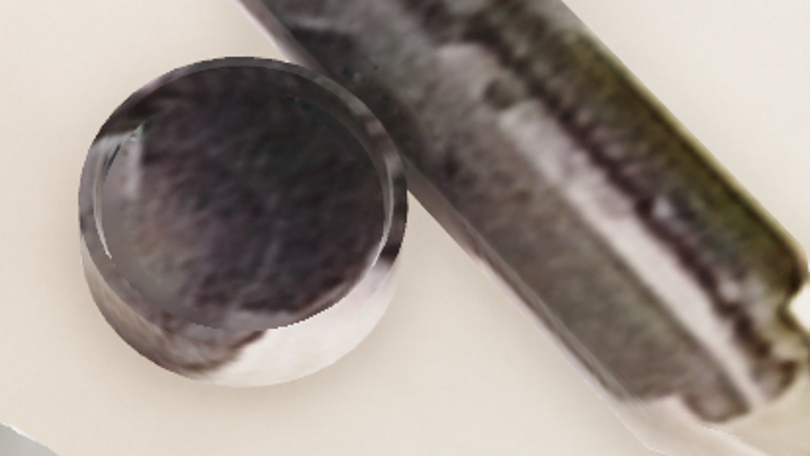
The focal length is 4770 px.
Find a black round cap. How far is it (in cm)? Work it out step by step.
Location: (198, 210)
Opposite edges: (243, 57), (243, 387)
Apparent span = 387 - 57 = 330 px
Actual span: about 4.5 cm
Distance = focal length * actual span / apparent span = 4770 * 4.5 / 330 = 65.0 cm
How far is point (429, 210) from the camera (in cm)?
64.4
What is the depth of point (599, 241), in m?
0.631
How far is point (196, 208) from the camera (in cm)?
63.7
